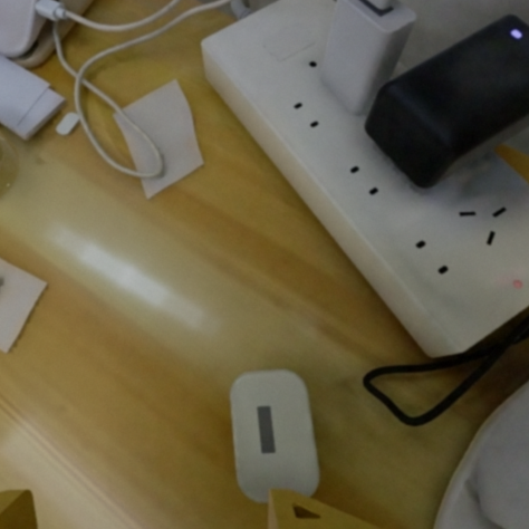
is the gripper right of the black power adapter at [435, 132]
nope
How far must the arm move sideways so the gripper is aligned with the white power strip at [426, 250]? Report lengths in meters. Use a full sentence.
Measured left/right from the fingertips, the white power strip at [426, 250] sits 0.10 m to the right.
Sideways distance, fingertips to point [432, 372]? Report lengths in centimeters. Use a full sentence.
The arm's lateral step to align the jaws with point [432, 372] is 10 cm to the right.
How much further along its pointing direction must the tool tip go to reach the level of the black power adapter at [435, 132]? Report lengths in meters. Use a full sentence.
Along the gripper's pointing direction, the black power adapter at [435, 132] lies ahead of the fingertips by 0.08 m.
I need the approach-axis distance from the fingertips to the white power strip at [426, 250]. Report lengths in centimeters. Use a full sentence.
The forward offset of the white power strip at [426, 250] from the gripper's fingertips along the tool axis is 8 cm.
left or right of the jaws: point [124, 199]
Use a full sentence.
From the hand's current position, point [124, 199] is to the left.
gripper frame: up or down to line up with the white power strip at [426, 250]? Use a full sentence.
For pointing at the white power strip at [426, 250], the required vertical shift in the tool frame is up.
